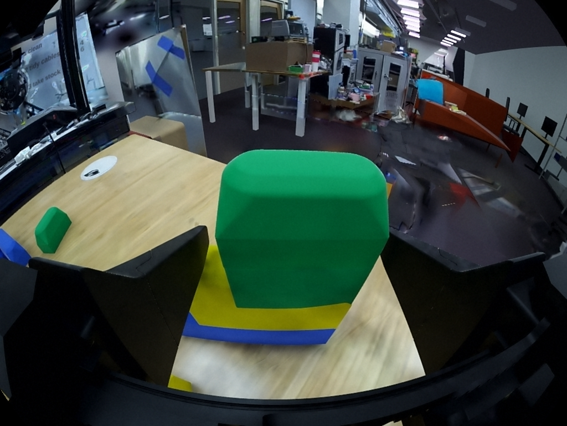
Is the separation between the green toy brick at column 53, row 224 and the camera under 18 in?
yes
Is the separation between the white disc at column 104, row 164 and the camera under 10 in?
no
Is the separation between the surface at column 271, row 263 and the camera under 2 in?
no
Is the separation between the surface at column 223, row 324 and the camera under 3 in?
no
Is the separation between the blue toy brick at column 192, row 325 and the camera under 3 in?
no
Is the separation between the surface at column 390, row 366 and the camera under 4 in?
no
